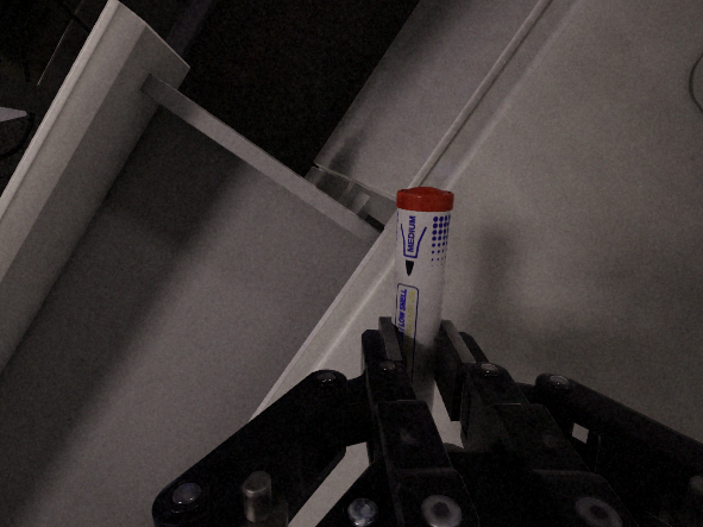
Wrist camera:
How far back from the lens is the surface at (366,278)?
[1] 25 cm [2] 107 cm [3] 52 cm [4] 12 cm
[1]

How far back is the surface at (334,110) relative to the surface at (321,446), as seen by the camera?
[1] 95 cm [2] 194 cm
[1]

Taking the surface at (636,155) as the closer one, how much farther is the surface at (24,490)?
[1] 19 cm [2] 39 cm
[1]

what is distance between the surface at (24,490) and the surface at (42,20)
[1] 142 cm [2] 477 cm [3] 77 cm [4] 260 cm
[3]

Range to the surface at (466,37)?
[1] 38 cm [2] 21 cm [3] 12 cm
[1]

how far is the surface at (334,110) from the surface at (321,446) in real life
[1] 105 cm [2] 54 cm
[1]

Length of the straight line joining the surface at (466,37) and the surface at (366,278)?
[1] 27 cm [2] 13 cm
[1]

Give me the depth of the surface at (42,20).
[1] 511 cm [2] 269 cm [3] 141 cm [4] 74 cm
[4]

